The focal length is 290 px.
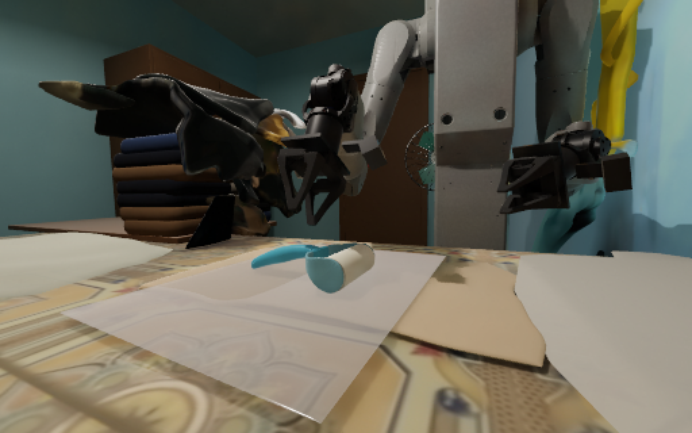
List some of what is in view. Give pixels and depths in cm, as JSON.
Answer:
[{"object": "dark garment", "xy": [248, 191], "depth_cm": 75.1}, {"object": "clear plastic bag", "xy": [306, 352], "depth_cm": 20.0}, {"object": "blue lint roller", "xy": [335, 259], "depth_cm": 31.6}, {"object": "translucent plastic bag", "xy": [80, 257], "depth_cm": 45.2}]

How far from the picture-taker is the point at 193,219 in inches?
30.12

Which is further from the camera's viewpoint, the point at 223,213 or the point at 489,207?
the point at 489,207

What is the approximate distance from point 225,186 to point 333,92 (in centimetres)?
52.7

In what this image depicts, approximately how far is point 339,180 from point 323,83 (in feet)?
0.519

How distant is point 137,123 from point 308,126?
0.549m

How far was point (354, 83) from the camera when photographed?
45.6cm

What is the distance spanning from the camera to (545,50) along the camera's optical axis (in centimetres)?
74.4

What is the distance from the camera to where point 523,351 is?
204 mm

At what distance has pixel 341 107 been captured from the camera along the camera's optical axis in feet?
1.481

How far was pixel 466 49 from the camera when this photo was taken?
700 millimetres

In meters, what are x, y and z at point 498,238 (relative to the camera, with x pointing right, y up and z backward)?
(0.406, -0.059, -0.762)

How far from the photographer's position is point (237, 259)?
19.64 inches

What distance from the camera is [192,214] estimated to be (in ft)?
2.485

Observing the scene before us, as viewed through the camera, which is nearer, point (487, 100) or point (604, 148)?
point (604, 148)

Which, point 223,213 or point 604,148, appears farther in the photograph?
point 223,213

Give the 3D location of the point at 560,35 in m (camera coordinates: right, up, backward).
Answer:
(0.535, 0.451, -0.714)

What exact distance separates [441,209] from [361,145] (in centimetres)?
49.8
